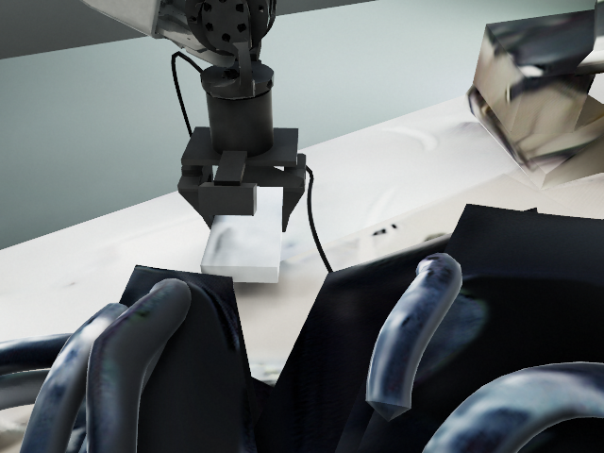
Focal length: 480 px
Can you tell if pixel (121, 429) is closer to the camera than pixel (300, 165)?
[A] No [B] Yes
B
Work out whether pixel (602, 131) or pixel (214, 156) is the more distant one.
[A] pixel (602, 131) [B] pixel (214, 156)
A
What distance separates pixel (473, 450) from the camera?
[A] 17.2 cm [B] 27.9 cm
A
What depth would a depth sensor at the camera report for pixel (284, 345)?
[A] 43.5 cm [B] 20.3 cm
A
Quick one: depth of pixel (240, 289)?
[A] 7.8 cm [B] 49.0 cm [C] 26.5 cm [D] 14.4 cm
B
